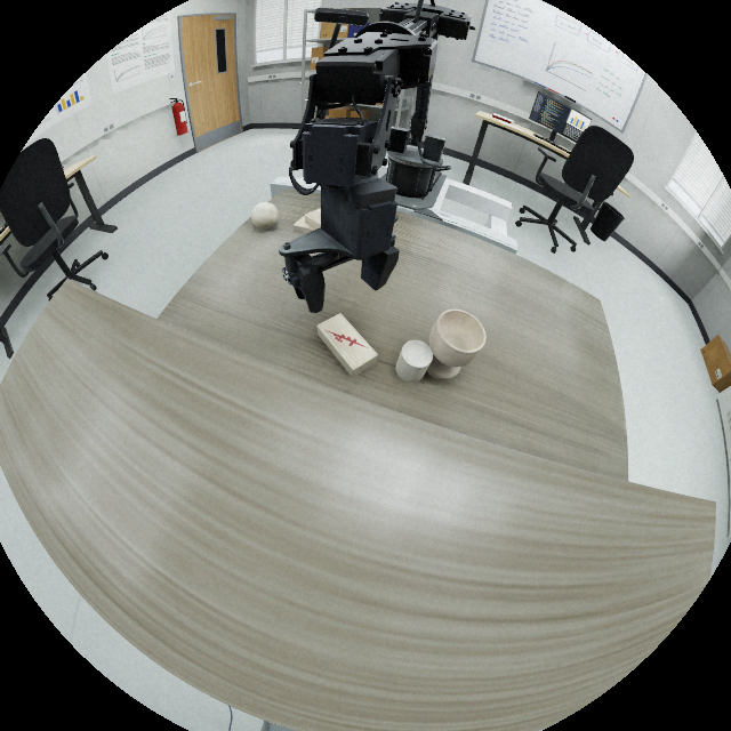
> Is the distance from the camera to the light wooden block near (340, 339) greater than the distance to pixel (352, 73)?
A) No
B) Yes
B)
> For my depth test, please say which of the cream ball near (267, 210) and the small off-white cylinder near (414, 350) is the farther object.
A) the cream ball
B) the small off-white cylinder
A)
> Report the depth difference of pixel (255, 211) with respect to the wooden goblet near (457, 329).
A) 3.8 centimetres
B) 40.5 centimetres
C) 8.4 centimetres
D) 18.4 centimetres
C)
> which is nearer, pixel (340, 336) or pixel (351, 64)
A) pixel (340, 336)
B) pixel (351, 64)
B)
